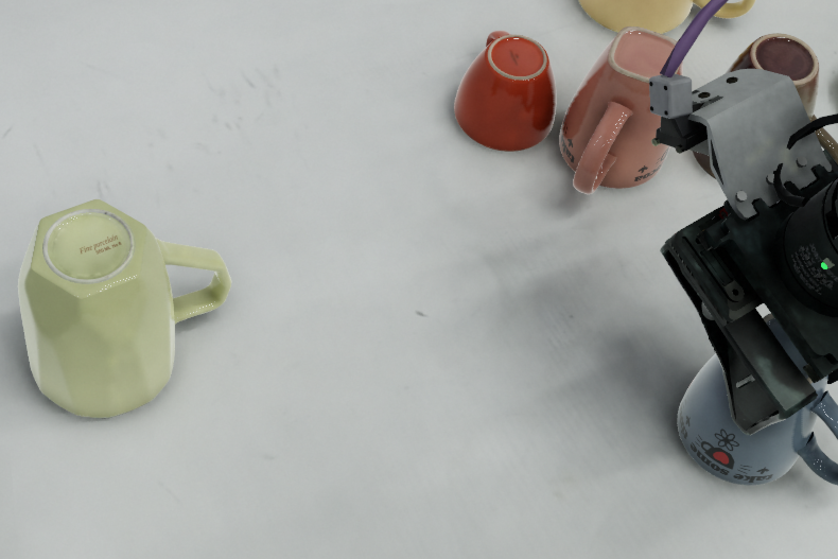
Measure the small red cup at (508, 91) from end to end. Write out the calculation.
Physical size ≈ 7.4 cm
Edges: (494, 149), (523, 36)
Size in the image = √((523 - 494)² + (149 - 36)²) = 117 px
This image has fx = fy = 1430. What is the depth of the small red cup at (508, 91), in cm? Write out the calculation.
Depth = focal length · physical size / size in the image = 1430 · 7.4 / 117 = 90.4 cm
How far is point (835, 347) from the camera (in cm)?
66.3
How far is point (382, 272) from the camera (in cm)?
86.5
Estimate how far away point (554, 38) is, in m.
0.978
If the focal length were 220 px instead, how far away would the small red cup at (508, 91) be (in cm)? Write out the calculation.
Depth = focal length · physical size / size in the image = 220 · 7.4 / 117 = 13.9 cm
